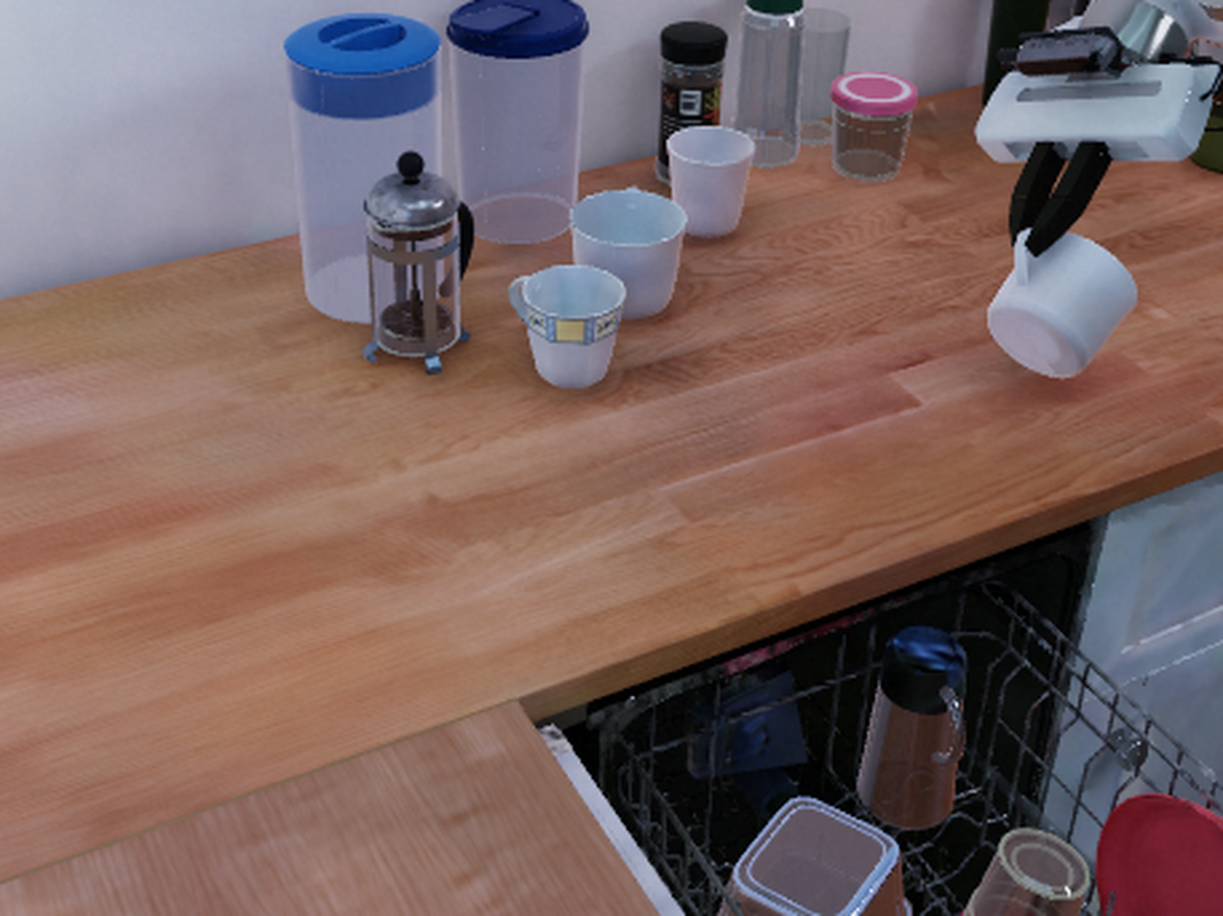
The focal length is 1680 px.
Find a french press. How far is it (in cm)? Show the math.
Position in the image: (400, 258)
Edges: (418, 152), (418, 355)
Apparent size = 355 - 152 = 203 px
Real size ≈ 17.2 cm
Depth = focal length × real size / apparent size = 1680 × 17.2 / 203 = 142.3 cm
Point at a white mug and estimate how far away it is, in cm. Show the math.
Position in the image: (616, 247)
Edges: (572, 253), (679, 253)
Apparent size = 679 - 572 = 107 px
Real size ≈ 9.2 cm
Depth = focal length × real size / apparent size = 1680 × 9.2 / 107 = 144.4 cm
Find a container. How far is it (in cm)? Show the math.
Position in the image: (504, 54)
Edges: (454, 117), (580, 117)
Apparent size = 580 - 454 = 126 px
Real size ≈ 11.6 cm
Depth = focal length × real size / apparent size = 1680 × 11.6 / 126 = 154.7 cm
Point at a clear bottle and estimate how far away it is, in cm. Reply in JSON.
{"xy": [758, 57], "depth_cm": 168.0}
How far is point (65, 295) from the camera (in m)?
1.498
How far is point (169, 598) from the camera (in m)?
1.147
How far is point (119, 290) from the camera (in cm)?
150.7
